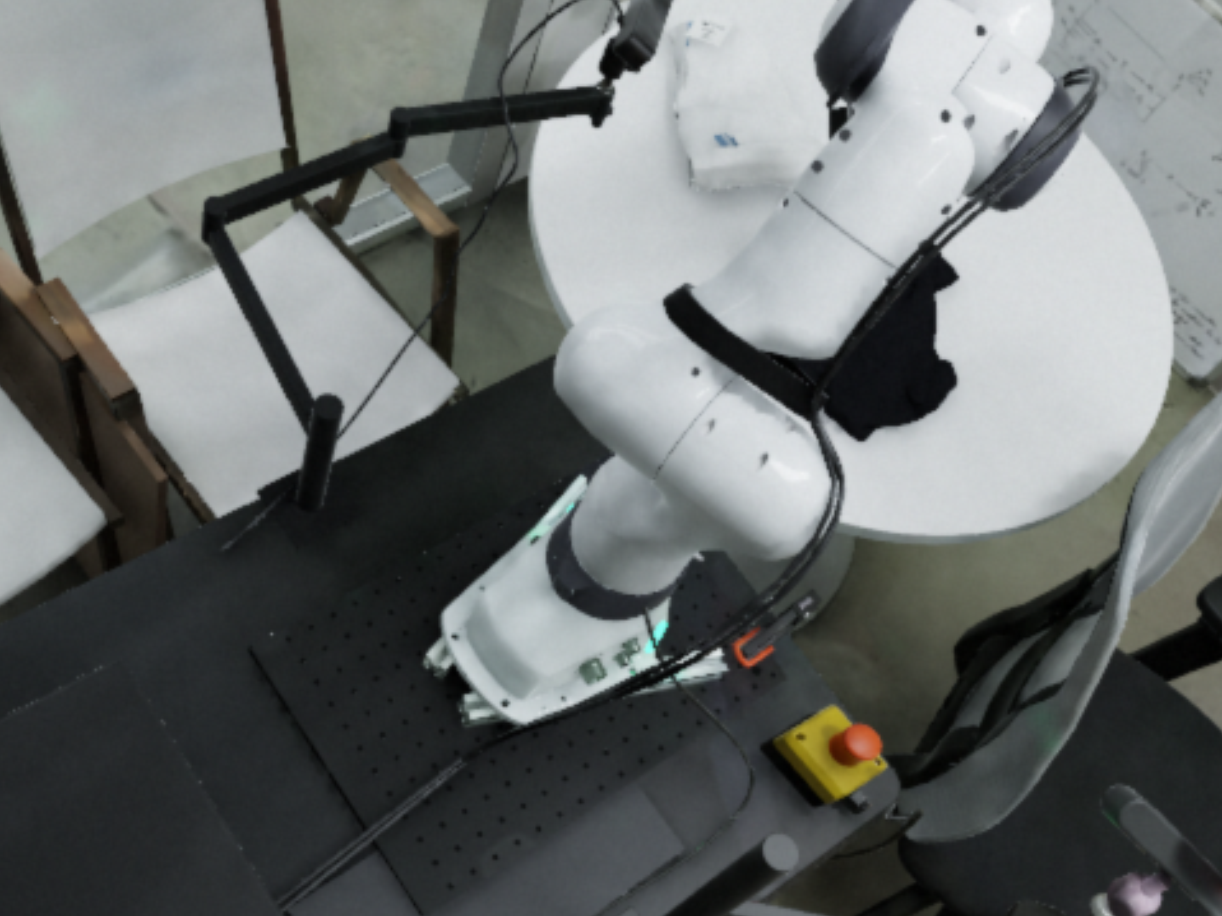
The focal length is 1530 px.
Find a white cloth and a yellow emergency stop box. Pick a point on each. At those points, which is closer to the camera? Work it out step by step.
White cloth: at (733, 80), depth: about 202.3 cm
Yellow emergency stop box: at (809, 736), depth: about 147.3 cm
Compare the depths: 147.3 < 202.3
Closer to the camera: yellow emergency stop box
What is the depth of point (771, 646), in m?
1.556
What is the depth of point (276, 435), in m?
2.018
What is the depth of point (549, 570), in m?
1.391
